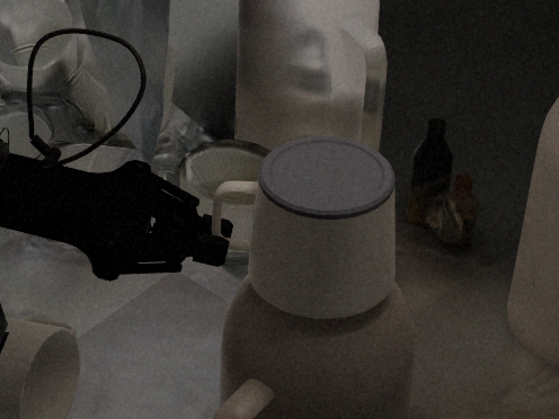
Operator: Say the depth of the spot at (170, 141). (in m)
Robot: About 1.44 metres.
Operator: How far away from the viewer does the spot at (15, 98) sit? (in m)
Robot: About 1.39 metres.
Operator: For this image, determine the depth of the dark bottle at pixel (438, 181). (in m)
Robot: About 1.31 metres.
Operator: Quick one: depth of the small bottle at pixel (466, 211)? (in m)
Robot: About 1.29 metres.
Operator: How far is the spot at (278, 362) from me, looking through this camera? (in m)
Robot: About 0.89 metres.
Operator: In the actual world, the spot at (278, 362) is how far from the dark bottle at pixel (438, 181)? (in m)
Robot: About 0.46 metres.
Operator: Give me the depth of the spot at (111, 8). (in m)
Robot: About 1.28 metres.
